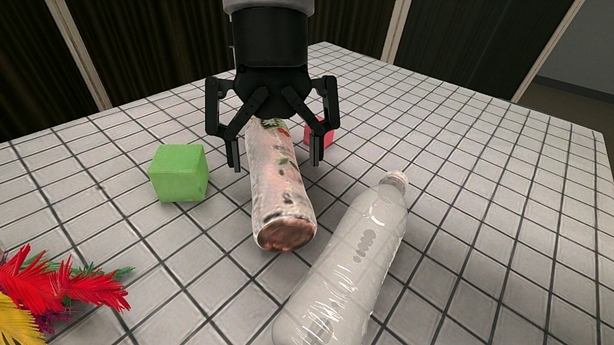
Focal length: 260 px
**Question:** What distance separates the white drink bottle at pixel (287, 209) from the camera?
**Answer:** approximately 0.238 m

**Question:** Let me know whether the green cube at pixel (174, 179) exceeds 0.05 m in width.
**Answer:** yep

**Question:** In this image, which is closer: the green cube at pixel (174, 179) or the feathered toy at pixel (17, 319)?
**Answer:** the feathered toy

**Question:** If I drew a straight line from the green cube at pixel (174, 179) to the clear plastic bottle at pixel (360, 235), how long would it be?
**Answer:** approximately 0.205 m

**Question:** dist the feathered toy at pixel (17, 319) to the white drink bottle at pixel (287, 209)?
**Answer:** approximately 0.213 m

